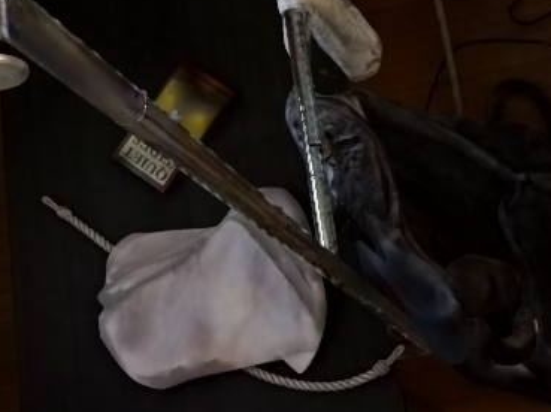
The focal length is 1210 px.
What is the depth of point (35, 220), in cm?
184.9
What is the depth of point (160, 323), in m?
1.692
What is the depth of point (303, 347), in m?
1.672
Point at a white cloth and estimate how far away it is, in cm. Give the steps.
Location: (208, 281)
Opposite edges: (103, 310), (323, 284)
Size in the image = sqrt((323 - 103)^2 + (310 - 284)^2) = 222 px
Physical size ≈ 32.3 cm
Distance from the camera = focal length * physical size / size in the image = 1210 * 32.3 / 222 = 176.0 cm
